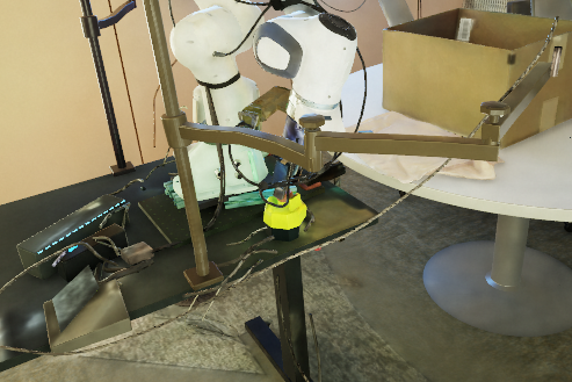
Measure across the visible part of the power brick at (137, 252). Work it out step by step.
Real size ~ 5.9 cm
Edge pixels: (122, 258), (150, 248)
Size in pixels = sqrt((150 - 122)**2 + (258 - 248)**2) = 30 px
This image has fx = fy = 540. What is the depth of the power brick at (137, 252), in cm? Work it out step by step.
Depth = focal length * real size / size in pixels = 540 * 5.9 / 30 = 106.2 cm
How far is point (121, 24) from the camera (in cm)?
251.6
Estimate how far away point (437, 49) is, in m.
1.50
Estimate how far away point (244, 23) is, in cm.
111.0
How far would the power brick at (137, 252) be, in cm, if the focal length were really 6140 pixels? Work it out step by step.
Depth = focal length * real size / size in pixels = 6140 * 5.9 / 30 = 1207.5 cm
